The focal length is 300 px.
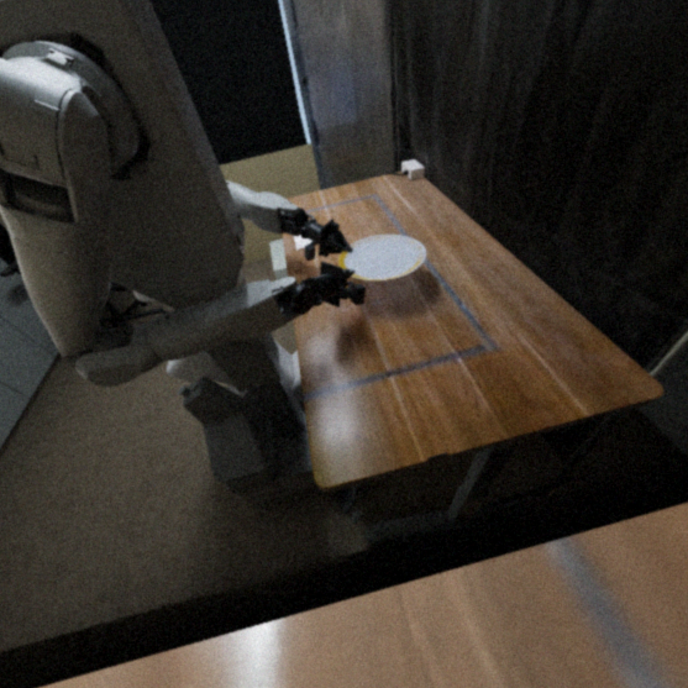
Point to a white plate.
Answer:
(408, 258)

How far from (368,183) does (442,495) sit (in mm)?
1555

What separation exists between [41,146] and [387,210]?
1.150 meters

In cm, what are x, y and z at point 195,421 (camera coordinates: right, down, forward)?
(-88.3, 47.3, 178.6)

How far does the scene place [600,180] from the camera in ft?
2.192

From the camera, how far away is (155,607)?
1.183 m

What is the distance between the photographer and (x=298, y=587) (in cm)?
114.9

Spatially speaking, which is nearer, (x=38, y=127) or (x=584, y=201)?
(x=38, y=127)

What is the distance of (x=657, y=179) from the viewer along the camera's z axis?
0.559m

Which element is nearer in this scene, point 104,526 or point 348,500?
point 348,500

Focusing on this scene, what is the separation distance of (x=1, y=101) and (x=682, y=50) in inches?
38.14

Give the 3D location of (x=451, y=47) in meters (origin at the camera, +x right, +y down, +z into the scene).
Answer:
(0.365, -0.987, 1.042)

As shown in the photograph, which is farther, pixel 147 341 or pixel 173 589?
pixel 173 589

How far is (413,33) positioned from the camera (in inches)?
49.21

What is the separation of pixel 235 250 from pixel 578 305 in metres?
0.887

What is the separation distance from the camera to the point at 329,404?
2.270 feet

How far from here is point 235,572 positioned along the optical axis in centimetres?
122.0

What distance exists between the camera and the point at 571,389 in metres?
0.619
